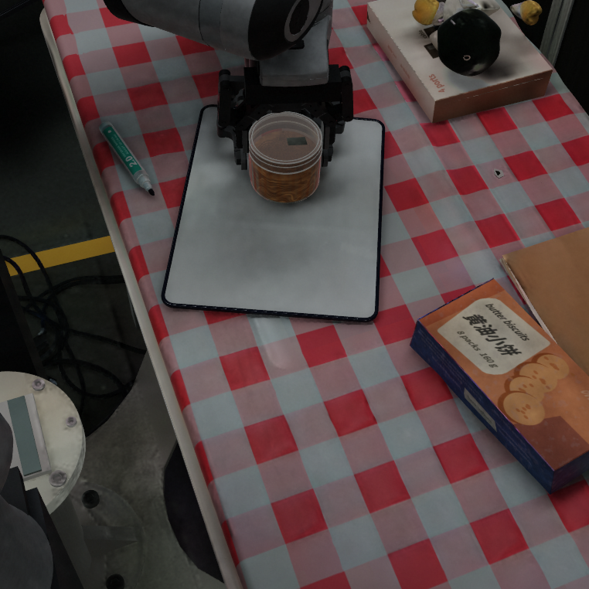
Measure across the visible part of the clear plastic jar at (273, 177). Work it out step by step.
Real span: about 7.9 cm
Opposite edges: (249, 177), (319, 179)
Span in the image = sqrt((319 - 249)^2 + (179 - 177)^2) = 70 px
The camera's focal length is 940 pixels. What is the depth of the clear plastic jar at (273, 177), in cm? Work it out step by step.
Depth = focal length * real span / span in the image = 940 * 7.9 / 70 = 106.1 cm
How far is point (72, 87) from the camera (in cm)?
117.6
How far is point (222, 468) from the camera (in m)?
0.878
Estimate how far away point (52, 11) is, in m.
1.252
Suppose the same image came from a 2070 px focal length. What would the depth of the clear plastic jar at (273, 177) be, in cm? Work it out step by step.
Depth = focal length * real span / span in the image = 2070 * 7.9 / 70 = 233.6 cm
